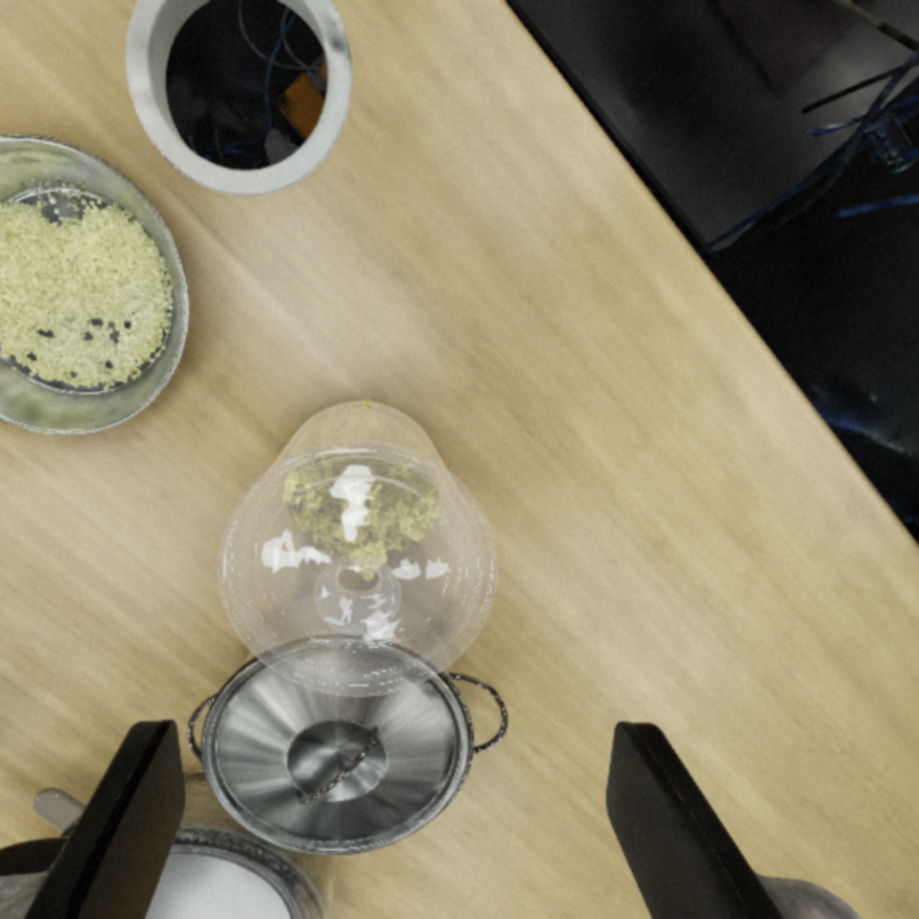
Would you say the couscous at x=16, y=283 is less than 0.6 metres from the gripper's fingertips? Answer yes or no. Yes.
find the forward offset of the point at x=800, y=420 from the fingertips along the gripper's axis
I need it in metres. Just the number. 0.176
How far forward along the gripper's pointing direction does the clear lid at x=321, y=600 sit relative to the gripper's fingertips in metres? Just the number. 0.051
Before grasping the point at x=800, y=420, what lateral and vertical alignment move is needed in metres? right by 0.208; up by 0.026
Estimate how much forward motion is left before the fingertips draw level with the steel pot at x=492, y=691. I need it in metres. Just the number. 0.126
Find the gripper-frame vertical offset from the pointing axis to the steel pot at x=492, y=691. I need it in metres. down by 0.096
